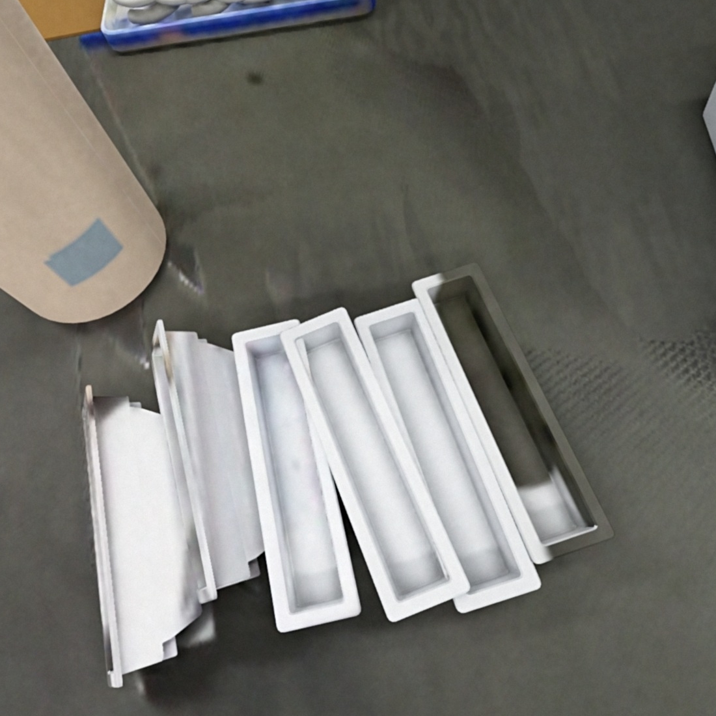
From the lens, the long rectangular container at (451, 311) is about 9 inches away.
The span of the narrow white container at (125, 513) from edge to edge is 2 inches.
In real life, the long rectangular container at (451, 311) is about 5 inches long.
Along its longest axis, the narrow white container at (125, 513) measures 5 inches.
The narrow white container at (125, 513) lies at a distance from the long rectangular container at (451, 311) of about 7 inches.
